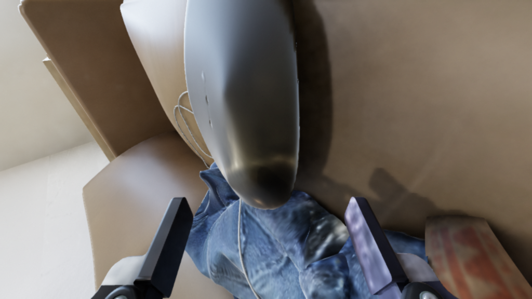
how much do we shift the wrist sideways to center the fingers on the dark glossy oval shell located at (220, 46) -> 41 millimeters to the left
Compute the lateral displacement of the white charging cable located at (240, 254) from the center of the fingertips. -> 37 millimeters to the left
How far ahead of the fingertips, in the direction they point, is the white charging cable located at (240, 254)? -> 43 millimeters
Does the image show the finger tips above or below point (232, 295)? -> above
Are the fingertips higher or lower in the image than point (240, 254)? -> higher
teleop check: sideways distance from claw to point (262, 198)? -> 6 millimeters to the left
